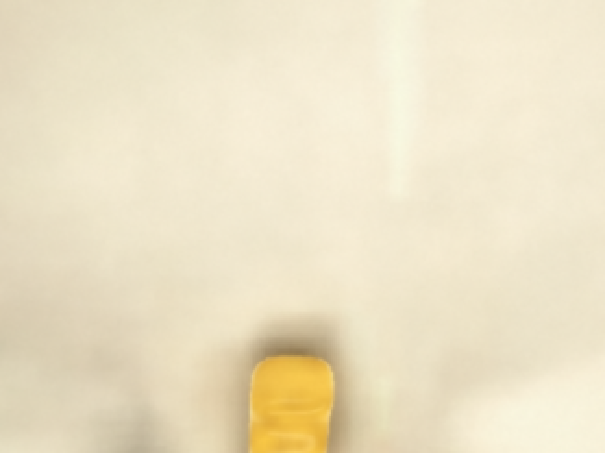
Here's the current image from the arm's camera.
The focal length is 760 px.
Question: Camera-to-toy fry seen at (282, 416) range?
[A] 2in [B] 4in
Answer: B

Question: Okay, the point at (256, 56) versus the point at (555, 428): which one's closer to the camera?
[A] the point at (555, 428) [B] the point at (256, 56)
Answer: B

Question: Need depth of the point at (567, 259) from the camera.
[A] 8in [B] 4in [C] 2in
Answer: B

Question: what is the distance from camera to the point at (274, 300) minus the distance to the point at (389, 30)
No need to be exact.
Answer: 1in

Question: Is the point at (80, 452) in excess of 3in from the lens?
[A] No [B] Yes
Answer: B

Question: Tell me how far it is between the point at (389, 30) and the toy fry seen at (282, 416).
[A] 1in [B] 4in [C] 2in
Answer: C

